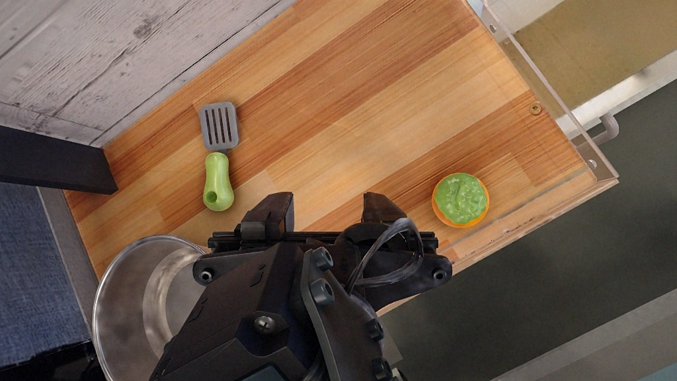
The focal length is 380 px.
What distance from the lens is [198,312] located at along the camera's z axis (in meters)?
0.084

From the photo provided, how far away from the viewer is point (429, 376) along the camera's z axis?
76.1 cm

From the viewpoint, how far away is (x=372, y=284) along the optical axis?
0.112 m

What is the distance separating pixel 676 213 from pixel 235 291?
2.834 ft

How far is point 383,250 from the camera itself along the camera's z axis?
0.484 feet

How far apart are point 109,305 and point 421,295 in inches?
24.16

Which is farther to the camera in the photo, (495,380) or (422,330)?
(422,330)

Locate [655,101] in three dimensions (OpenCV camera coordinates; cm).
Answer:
(58.4, -16.4, 70.1)

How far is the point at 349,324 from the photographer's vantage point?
0.082 metres

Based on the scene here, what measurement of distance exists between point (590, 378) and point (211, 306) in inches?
21.99

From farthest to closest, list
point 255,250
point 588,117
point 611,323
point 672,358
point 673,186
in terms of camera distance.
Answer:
point 673,186 > point 611,323 > point 672,358 > point 588,117 > point 255,250

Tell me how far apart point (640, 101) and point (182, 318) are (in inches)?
33.02

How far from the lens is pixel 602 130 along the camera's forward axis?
0.719m

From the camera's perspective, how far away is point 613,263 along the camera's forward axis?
697 millimetres

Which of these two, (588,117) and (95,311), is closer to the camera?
(95,311)

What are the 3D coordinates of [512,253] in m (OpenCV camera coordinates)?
(0.338, 0.123, 0.741)

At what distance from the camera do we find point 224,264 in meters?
0.148
